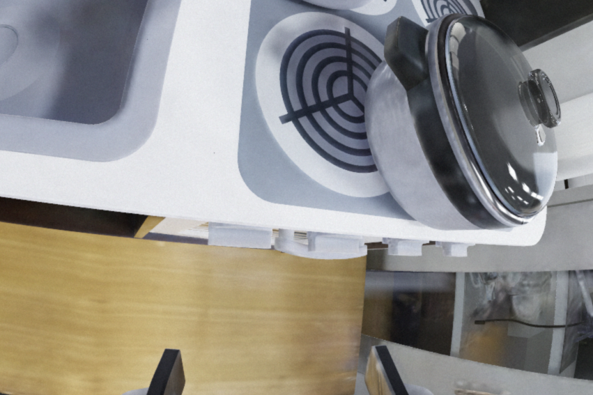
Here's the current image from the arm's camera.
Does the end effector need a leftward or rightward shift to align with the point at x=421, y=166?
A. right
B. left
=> A.
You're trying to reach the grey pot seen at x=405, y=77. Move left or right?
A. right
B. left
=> A.
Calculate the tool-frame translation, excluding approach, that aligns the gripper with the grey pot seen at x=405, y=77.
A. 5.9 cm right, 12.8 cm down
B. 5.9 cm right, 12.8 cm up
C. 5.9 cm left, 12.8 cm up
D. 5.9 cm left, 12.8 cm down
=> B.
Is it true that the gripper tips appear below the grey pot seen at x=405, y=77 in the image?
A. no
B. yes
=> B.
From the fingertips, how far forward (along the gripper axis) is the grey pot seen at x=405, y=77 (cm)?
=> 1.5 cm
